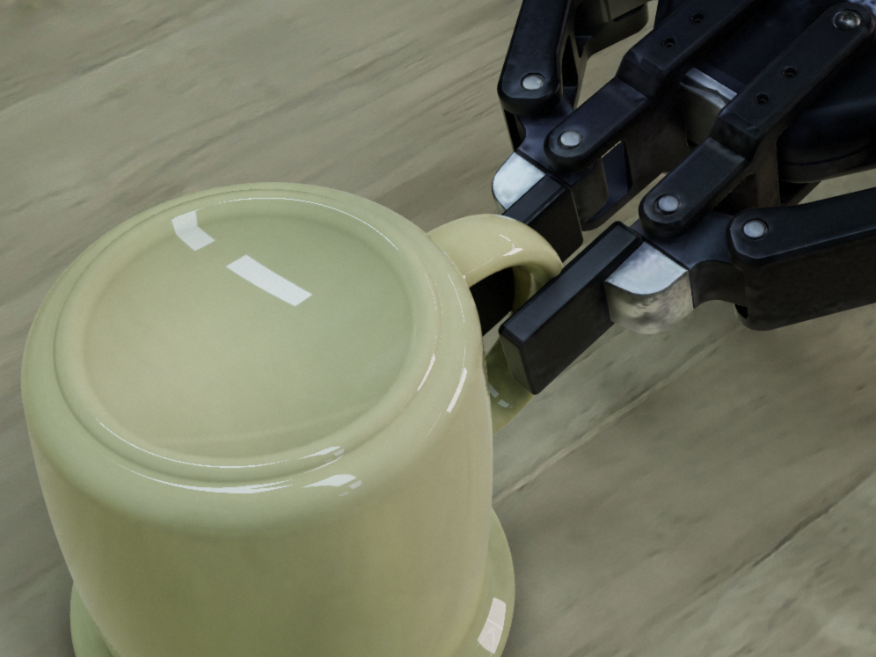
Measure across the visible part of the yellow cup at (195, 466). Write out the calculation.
Physical span ≈ 8.8 cm
Opposite edges: (30, 443), (494, 510)
Span in the image = √((494 - 30)² + (510 - 443)²) = 469 px
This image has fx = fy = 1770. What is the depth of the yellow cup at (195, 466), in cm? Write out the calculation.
Depth = focal length × physical span / span in the image = 1770 × 8.8 / 469 = 33.2 cm
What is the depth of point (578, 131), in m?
0.39
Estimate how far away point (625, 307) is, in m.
0.37
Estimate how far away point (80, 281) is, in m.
0.33
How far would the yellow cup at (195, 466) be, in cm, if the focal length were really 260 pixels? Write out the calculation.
Depth = focal length × physical span / span in the image = 260 × 8.8 / 469 = 4.9 cm
